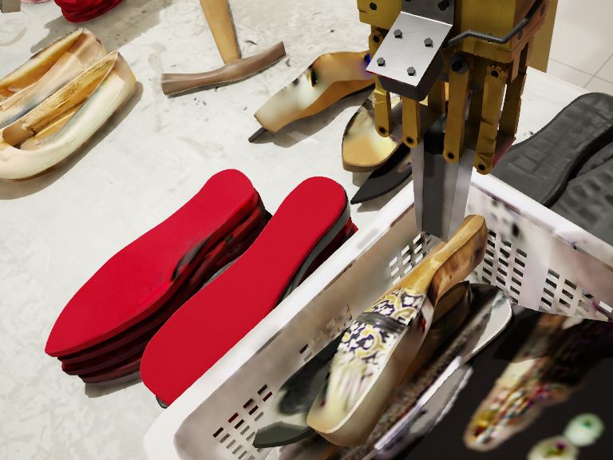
Pick the farther one: the spot at pixel (459, 122) or the hammer @ (219, 13). Use a full sentence.

Out of the spot at pixel (459, 122) and the hammer @ (219, 13), the one further from the camera is the hammer @ (219, 13).

How far away from the viewer does the lasted sandal @ (346, 398) sit in centimeters? Tell me briefly.

The lasted sandal @ (346, 398) is at a depth of 45.6 cm.

the spot at pixel (499, 450) further than 28 cm from cam

yes

If you stretched a string from the lasted sandal @ (346, 398) straight to the hammer @ (219, 13), how long would it be in centimeters? Use a full sentence.

From the lasted sandal @ (346, 398) to the hammer @ (219, 13) it is 63.1 cm.

